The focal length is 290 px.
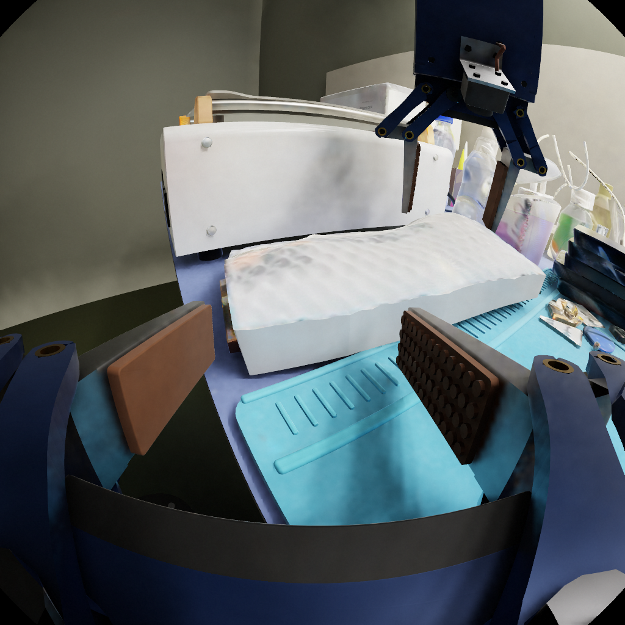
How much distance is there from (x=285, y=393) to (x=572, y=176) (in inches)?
24.29

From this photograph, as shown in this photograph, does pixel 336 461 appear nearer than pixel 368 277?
Yes

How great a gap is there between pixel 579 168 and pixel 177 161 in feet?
2.045

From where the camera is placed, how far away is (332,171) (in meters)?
0.204

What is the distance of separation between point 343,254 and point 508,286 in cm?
9.1

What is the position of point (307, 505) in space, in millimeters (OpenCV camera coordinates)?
(-1, 50, 63)

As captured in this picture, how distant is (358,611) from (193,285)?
18.2 cm

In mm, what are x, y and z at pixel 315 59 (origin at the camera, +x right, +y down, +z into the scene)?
(11, -1059, 873)

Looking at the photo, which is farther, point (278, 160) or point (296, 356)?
point (278, 160)

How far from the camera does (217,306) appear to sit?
151mm

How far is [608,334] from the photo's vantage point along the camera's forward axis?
0.127 m

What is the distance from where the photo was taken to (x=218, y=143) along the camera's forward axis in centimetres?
15.4

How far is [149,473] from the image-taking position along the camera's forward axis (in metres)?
0.708

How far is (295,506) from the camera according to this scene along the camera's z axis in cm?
6.2

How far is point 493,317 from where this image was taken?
14.1 centimetres

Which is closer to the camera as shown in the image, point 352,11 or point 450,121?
point 450,121

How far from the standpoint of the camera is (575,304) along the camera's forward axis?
0.156 metres
